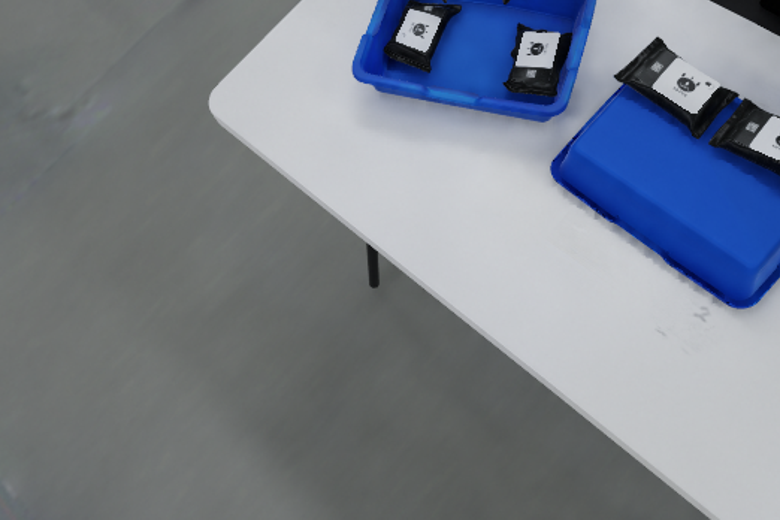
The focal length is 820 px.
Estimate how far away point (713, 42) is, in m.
1.196
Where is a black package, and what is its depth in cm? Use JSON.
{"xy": [423, 20], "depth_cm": 127.6}
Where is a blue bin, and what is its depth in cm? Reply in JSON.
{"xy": [731, 235], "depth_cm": 100.2}
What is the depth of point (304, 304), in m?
1.972
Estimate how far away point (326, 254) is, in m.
2.012
